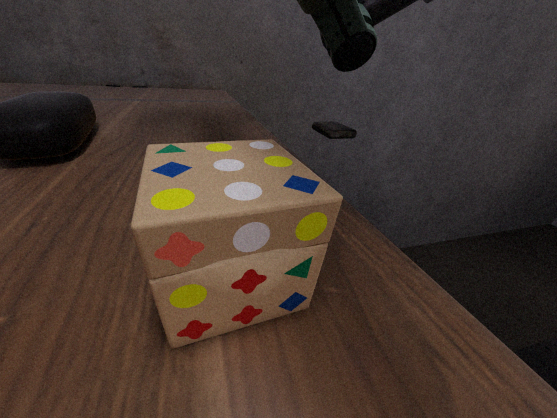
How far into the scene is the black glasses case located at (x=45, y=123), counting from the camera? Use a full sentence.
The distance from the camera to the black glasses case located at (x=45, y=123) is 161 mm.
How much distance separates the camera from the wooden puzzle cube located at (x=239, y=241)? Use a full sentence.
The photo places the wooden puzzle cube located at (x=239, y=241) at a depth of 59 mm.
I'm wondering how far the wooden puzzle cube located at (x=239, y=241) is from the spot at pixel (x=283, y=261). Use a full sentence.
The spot at pixel (x=283, y=261) and the wooden puzzle cube located at (x=239, y=241) sit about 19 mm from each other.
Does the camera see the spot at pixel (x=434, y=168) at a greater distance than the spot at pixel (x=91, y=32)? Write 1 for yes and 0 for no.
1
Which object, the spot at pixel (x=193, y=338) or the spot at pixel (x=506, y=273), has more distance to the camera? Use a full sentence.
Depth comparison of the spot at pixel (x=193, y=338) and the spot at pixel (x=506, y=273): the farther is the spot at pixel (x=506, y=273).
Using depth, how far is the black glasses case located at (x=45, y=123) from the spot at pixel (x=37, y=371)? Use a full sentence.
The actual distance between the black glasses case located at (x=45, y=123) and the spot at pixel (x=37, y=371) is close to 191 mm.
Is the spot at pixel (x=283, y=261) or is the spot at pixel (x=311, y=123) the farther one from the camera? Use a full sentence.
Between the spot at pixel (x=311, y=123) and the spot at pixel (x=283, y=261), the one that lies farther from the camera is the spot at pixel (x=311, y=123).
What's the distance to the spot at pixel (x=37, y=371) from the camera position? Use a full sentence.
The spot at pixel (x=37, y=371) appears at a camera distance of 64 mm.
